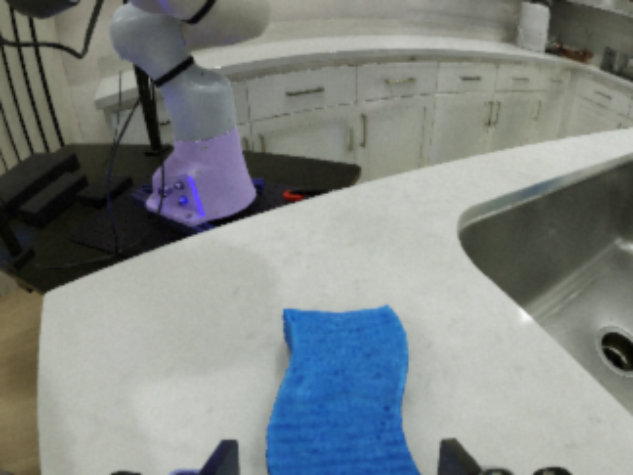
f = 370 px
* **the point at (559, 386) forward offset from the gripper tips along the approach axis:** 44 mm
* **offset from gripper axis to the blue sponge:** right: 9 mm; up: 17 mm
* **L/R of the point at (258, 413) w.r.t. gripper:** left
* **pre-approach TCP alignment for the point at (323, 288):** left: 8 mm; up: 76 mm
